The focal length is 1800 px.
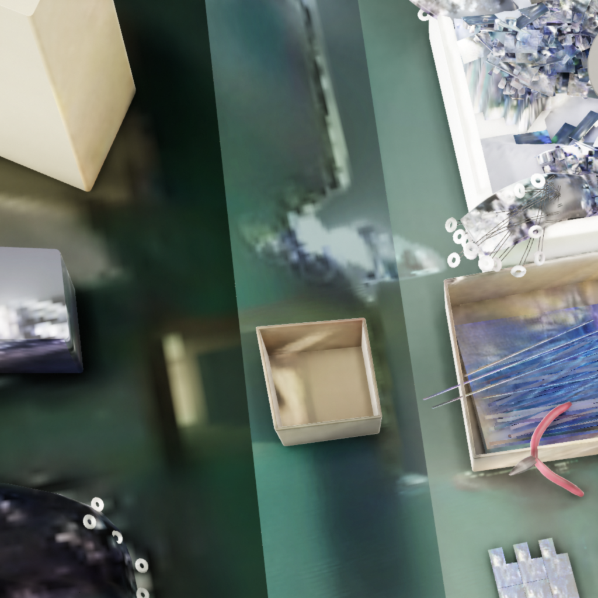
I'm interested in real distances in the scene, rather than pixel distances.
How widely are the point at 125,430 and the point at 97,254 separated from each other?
0.731 feet

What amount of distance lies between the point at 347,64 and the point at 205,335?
1.293ft

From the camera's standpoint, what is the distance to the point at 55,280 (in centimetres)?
199.7

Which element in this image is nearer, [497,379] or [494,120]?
[497,379]

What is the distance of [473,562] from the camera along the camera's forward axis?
6.390 feet

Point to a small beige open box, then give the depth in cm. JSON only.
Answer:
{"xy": [336, 378], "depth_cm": 203.8}

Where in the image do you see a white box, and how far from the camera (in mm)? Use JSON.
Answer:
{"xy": [447, 64], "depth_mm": 2076}

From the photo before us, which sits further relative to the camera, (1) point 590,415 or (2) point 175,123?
(2) point 175,123

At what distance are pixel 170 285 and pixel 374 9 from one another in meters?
0.445

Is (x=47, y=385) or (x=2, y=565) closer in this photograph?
(x=2, y=565)

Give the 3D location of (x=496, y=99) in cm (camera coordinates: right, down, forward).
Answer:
(23.2, -23.4, 212.0)

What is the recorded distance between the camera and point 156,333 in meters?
2.075

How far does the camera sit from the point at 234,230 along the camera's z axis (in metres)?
2.124

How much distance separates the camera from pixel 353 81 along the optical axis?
2.200 m

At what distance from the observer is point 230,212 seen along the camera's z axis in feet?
7.003

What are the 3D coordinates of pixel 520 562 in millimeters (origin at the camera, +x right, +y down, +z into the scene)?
(237, 282, 1932)

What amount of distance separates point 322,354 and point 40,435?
33.1 centimetres

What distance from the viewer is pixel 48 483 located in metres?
2.008

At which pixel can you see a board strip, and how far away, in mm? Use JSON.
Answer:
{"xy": [558, 567], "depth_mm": 1928}

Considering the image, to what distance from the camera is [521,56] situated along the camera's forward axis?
205.4 centimetres
